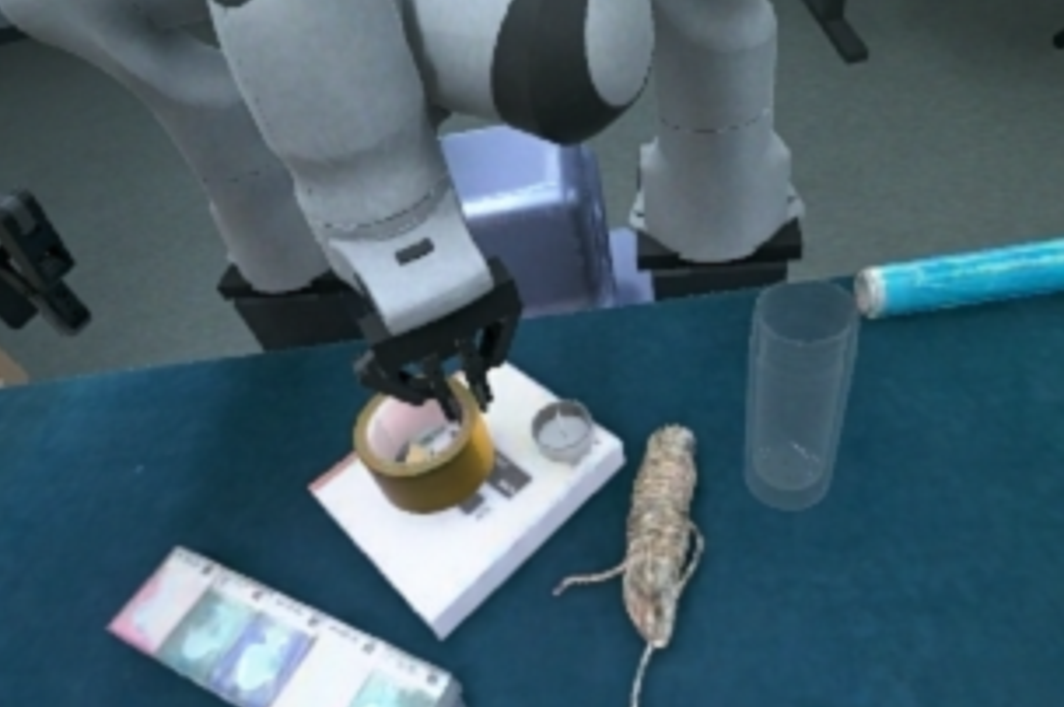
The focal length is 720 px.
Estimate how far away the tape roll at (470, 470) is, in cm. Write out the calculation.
True size ≈ 9.5 cm
Edge pixels: (368, 469), (485, 422)
Apparent size = √((485 − 368)² + (469 − 422)²) = 126 px
Distance from the camera = focal length × true size / apparent size = 720 × 9.5 / 126 = 54.3 cm
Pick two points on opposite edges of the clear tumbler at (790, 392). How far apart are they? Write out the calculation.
True size ≈ 6.1 cm
Edge pixels: (749, 388), (846, 398)
Apparent size = √((846 − 749)² + (398 − 388)²) = 98 px
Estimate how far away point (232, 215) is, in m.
0.781
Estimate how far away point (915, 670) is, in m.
0.469
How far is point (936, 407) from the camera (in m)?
0.598
